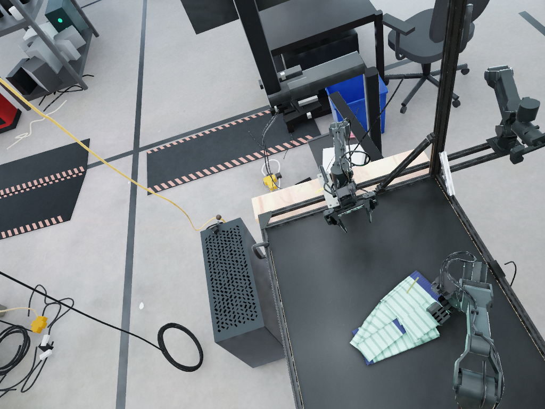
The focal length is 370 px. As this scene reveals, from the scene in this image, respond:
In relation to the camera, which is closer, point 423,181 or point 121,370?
point 423,181

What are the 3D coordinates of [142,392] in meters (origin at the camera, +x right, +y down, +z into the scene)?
(-0.752, 1.092, 2.164)

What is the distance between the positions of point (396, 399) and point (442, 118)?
0.895 metres

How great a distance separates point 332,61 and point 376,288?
3.800 feet

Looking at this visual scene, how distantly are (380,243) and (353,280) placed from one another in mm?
179

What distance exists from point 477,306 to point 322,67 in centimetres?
136.3

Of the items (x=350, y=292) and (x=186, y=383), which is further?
(x=186, y=383)

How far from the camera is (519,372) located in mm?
1063

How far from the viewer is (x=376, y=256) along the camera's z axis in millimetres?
1370

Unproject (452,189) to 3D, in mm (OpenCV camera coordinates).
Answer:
(673, -55, 1396)

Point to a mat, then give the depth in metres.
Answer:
(262, 156), 2.963 metres

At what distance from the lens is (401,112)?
9.251 feet

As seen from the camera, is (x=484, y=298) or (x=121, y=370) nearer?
(x=484, y=298)

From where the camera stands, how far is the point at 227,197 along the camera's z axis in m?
2.828

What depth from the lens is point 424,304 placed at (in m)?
1.222

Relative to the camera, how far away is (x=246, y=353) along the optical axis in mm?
1830

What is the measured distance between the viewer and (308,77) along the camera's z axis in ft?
6.076

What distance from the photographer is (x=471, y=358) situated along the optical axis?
1.113 meters
